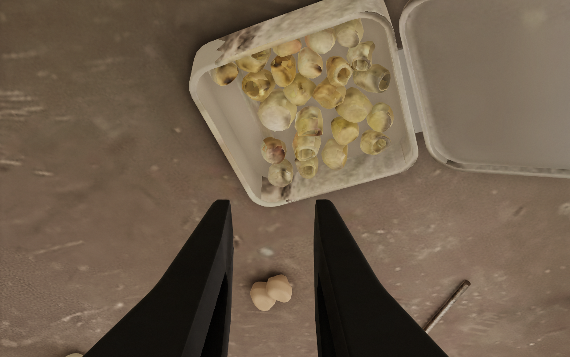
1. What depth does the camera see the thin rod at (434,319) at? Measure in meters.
0.264 meters
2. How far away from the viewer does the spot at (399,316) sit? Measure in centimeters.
7.9 centimeters
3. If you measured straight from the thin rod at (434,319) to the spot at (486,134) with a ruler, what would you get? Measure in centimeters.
12.4 centimeters
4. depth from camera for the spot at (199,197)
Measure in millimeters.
213 millimeters
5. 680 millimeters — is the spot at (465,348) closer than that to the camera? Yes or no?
yes
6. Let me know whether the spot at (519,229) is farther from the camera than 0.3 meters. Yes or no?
no
